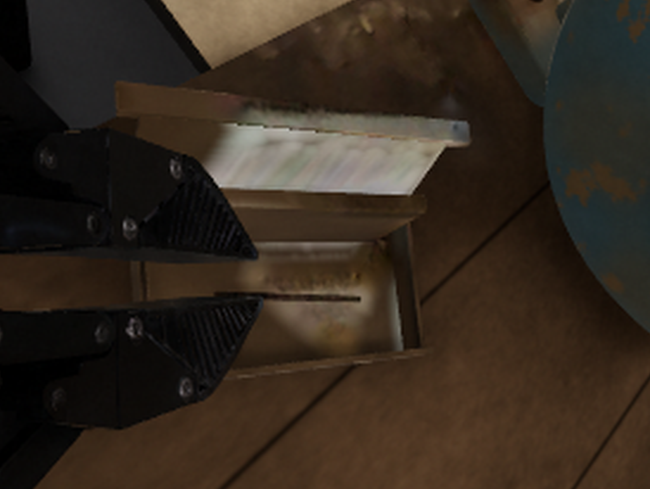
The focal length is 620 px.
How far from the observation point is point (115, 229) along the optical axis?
137 mm

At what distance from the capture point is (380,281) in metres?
0.323

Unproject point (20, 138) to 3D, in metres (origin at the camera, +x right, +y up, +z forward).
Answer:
(-0.052, 0.018, 0.128)

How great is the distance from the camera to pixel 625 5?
231mm

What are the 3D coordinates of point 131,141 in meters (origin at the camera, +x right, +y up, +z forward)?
(-0.038, 0.021, 0.144)

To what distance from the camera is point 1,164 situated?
0.397 ft

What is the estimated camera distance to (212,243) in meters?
0.176

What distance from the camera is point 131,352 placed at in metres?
0.138

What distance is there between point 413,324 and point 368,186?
0.072 metres

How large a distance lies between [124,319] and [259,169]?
0.483ft

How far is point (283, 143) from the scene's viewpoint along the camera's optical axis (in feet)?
0.862

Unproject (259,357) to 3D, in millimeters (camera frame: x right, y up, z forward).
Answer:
(-26, -53, 294)

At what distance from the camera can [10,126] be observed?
4.81 inches

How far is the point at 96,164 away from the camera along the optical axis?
0.133m
